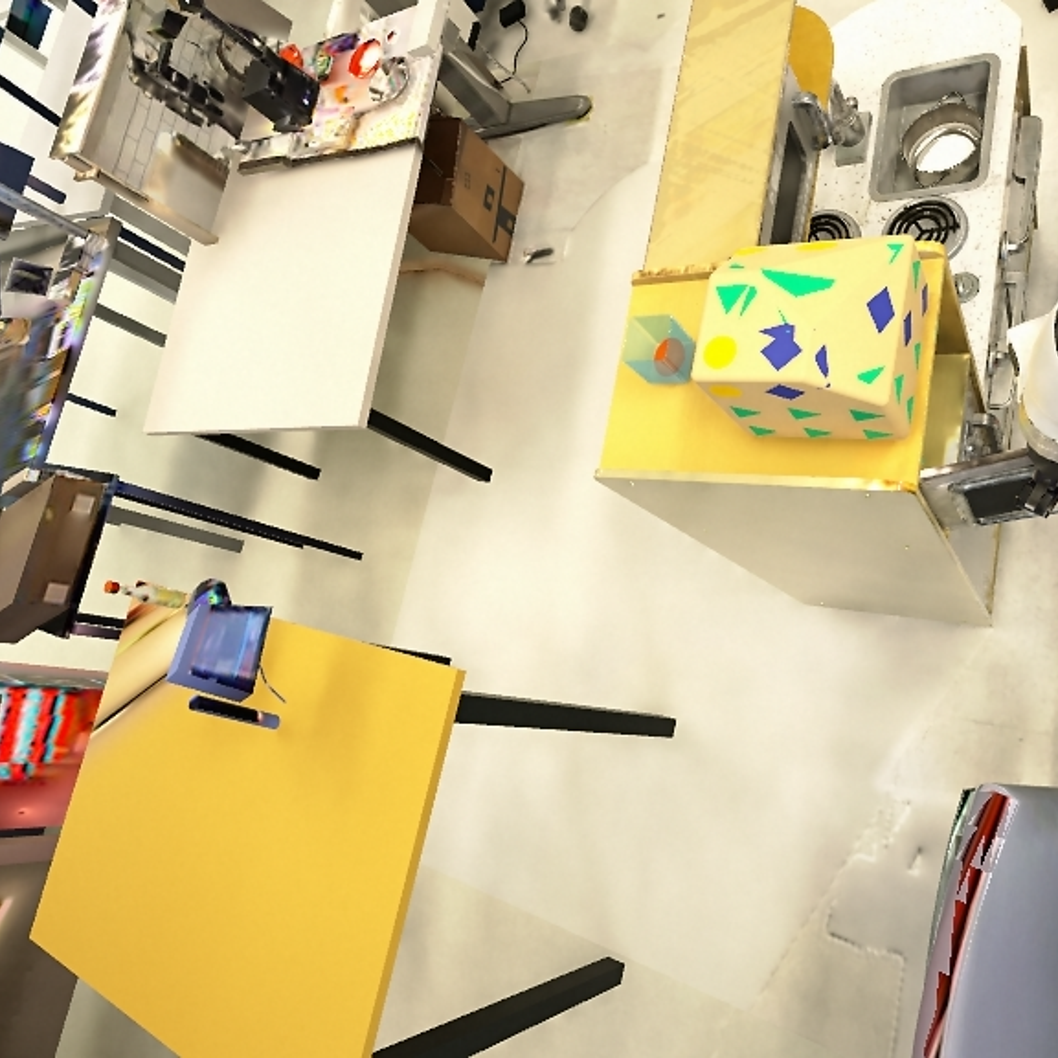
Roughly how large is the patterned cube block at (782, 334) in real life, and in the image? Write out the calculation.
Real size: about 23.6 cm
Endpoints: (700, 332), (921, 338)
Apparent size = sqrt((921 - 700)^2 + (338 - 332)^2) = 221 px
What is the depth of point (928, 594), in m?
1.459
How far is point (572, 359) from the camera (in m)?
2.422
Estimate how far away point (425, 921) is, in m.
2.233
